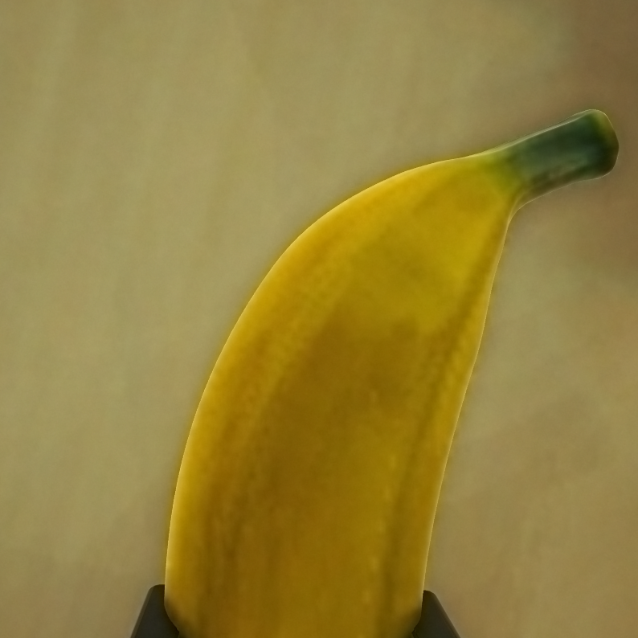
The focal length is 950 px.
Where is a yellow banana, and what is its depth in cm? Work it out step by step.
Position in the image: (382, 275)
Edges: (229, 336), (456, 425)
Apparent span = sqrt((456 - 229)^2 + (425 - 336)^2) = 244 px
True span: about 3.4 cm
Distance from the camera = focal length * true span / apparent span = 950 * 3.4 / 244 = 13.2 cm
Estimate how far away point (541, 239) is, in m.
0.198
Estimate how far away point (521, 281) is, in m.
0.198
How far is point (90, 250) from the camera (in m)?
0.197
